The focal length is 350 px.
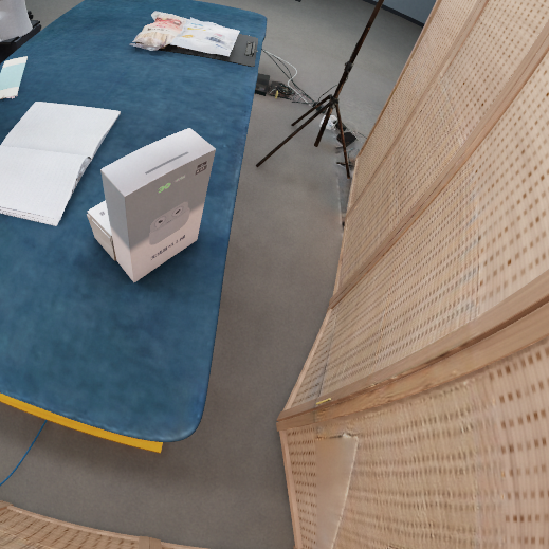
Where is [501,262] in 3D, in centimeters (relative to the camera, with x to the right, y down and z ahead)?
(31.6, -1.3, 41.1)

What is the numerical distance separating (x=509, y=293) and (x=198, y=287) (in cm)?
41.9

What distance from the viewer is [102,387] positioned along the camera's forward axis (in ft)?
1.240

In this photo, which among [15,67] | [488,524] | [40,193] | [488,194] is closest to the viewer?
[488,524]

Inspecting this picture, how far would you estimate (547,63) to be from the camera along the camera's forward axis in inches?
16.15

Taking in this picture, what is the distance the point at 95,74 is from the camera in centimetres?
65.1

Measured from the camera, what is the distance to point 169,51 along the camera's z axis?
0.766 meters

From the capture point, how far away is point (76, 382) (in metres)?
0.370

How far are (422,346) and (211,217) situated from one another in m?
0.404

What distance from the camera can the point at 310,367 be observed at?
117.5cm

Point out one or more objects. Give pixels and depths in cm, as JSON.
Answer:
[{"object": "dark grey clipboard", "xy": [243, 55], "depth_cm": 84.1}, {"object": "tall white box", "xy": [145, 231], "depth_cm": 37.7}, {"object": "green cream strip", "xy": [15, 70], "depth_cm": 59.1}, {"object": "open notebook", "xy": [29, 180], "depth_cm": 45.9}, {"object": "tripod", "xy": [333, 98], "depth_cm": 147.9}]

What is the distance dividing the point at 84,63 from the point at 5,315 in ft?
2.190

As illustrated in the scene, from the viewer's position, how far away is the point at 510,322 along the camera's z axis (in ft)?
1.145

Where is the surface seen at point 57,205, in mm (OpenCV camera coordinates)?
(-338, -107, 461)

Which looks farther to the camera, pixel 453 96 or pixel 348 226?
pixel 348 226

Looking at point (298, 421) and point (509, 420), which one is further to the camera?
point (298, 421)

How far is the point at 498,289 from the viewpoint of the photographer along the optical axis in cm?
39.4

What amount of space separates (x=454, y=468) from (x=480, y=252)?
1.077 feet
